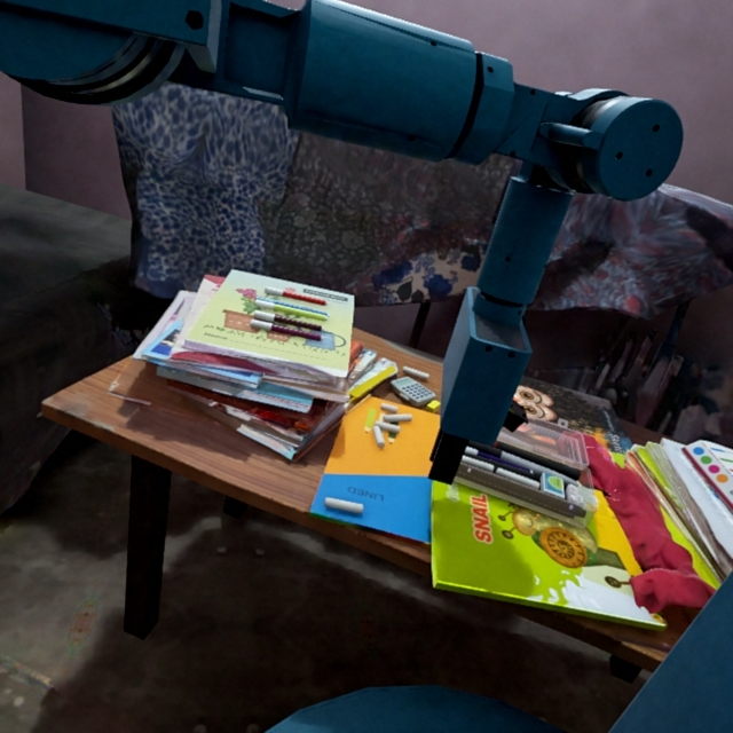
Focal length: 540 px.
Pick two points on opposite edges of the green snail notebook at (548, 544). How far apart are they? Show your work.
Actual span ≈ 20.9 cm
Edge pixels: (432, 522), (636, 561)
Span in the image = √((636 − 432)² + (561 − 522)²) = 208 px
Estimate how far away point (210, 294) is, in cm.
69.3
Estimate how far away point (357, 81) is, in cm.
27.7
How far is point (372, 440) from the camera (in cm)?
62.0
